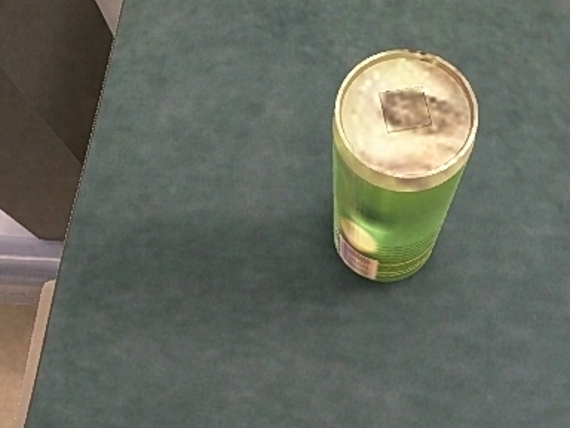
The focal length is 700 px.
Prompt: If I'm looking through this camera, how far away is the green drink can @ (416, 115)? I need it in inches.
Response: 10.8 inches

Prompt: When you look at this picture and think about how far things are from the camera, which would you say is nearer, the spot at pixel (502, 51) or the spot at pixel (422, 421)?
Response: The spot at pixel (422, 421)

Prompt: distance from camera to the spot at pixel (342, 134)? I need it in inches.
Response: 10.8 inches

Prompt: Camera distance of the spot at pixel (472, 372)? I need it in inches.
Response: 14.9 inches

